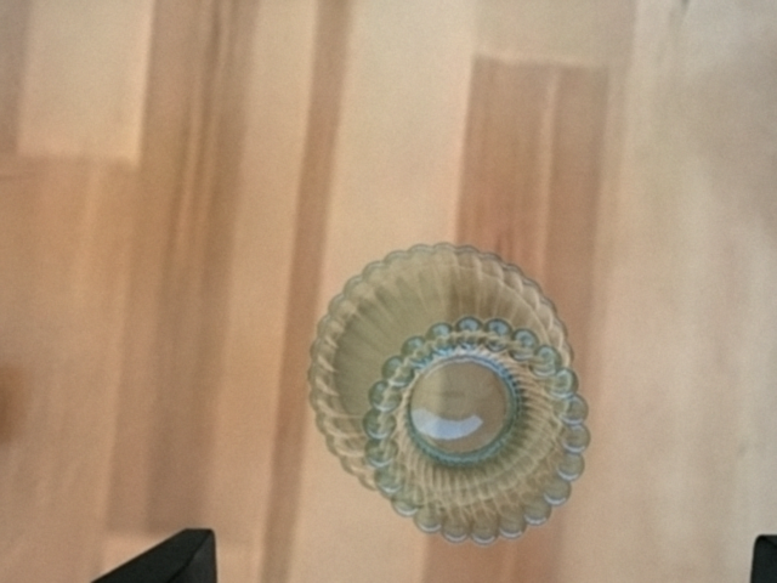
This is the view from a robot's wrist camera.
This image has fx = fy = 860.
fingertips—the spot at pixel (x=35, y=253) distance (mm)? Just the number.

167

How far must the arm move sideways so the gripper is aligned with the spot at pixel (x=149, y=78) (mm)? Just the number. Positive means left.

78

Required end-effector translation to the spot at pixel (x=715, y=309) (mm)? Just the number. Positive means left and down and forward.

-74, -4, 127

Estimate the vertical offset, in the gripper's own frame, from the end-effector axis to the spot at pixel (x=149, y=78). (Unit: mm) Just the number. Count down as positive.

-65

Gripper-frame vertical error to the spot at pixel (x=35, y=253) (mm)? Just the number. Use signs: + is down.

-19

